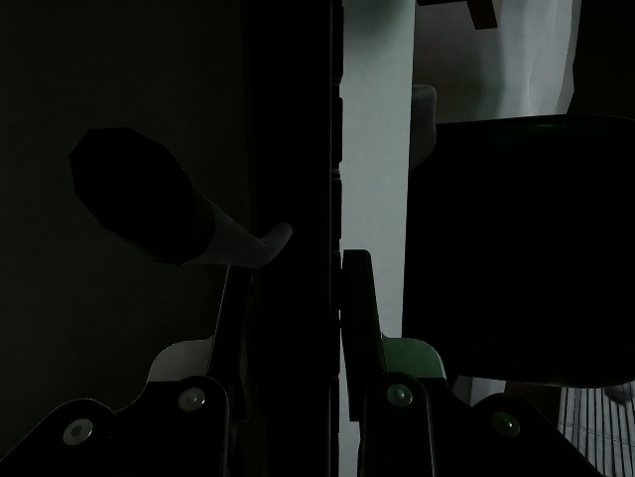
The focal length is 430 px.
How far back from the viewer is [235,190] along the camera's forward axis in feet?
0.572

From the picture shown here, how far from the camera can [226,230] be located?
0.024 meters

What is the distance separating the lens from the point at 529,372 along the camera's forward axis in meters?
0.850

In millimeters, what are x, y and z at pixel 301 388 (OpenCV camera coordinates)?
(-4, 34, 100)

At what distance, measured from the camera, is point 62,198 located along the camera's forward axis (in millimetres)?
116

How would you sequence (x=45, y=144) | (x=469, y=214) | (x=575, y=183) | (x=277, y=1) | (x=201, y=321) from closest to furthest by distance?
(x=277, y=1) → (x=45, y=144) → (x=201, y=321) → (x=575, y=183) → (x=469, y=214)

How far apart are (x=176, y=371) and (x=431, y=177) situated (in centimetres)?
71.5

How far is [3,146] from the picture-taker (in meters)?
0.102

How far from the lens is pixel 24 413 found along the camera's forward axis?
0.377ft

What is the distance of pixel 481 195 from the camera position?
730 mm

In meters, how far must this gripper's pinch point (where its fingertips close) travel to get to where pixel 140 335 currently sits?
0.063

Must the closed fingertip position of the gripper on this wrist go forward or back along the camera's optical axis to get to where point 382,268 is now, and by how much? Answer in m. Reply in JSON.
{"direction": "forward", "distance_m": 0.207}

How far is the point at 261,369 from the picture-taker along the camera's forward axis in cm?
9.7

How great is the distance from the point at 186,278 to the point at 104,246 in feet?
0.116

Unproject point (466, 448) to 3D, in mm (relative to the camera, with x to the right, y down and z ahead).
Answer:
(27, 37, 77)

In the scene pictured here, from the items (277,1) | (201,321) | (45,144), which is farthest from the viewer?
(201,321)

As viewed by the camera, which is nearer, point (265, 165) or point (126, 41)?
point (265, 165)

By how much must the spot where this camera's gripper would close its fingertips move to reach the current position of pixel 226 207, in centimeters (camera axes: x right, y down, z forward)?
(-3.2, -2.4, 5.0)

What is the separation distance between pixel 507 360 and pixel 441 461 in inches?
34.34

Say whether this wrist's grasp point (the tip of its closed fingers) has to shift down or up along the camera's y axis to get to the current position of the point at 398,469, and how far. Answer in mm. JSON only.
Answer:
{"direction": "down", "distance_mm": 26}

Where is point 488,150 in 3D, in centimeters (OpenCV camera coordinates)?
(28.0, -14.4, 70.7)

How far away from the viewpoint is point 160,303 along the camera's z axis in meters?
0.149

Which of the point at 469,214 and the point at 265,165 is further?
the point at 469,214

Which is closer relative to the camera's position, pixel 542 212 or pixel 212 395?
pixel 212 395

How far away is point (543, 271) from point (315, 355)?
0.748 m

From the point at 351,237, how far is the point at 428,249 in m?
0.560

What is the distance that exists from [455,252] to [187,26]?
2.337 feet
